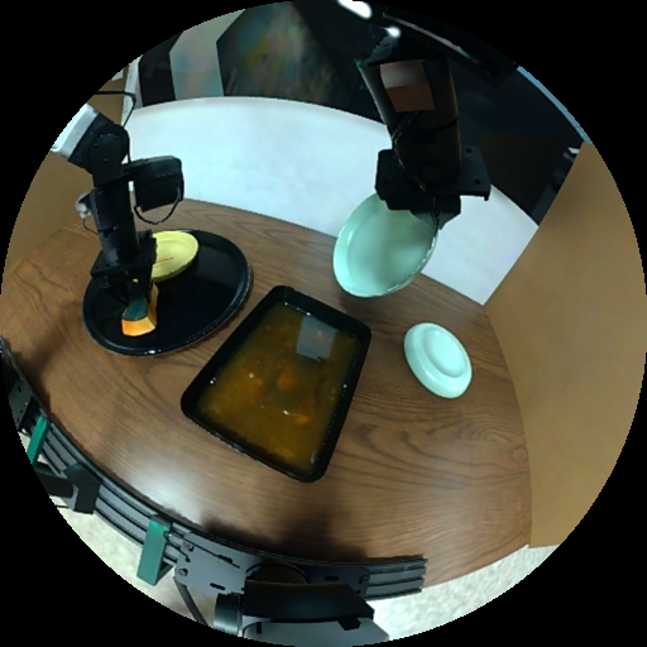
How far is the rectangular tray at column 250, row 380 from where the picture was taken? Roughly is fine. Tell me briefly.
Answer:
About 29 centimeters from the camera.
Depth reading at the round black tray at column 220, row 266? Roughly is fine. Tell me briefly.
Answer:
I'd estimate 43 centimeters.
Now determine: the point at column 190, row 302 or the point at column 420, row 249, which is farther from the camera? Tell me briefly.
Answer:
The point at column 190, row 302 sits farther back.
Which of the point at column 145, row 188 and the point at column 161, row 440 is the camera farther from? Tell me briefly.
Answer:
the point at column 161, row 440
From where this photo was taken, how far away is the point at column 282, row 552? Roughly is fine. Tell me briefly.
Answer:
It's roughly 16 centimeters from the lens.
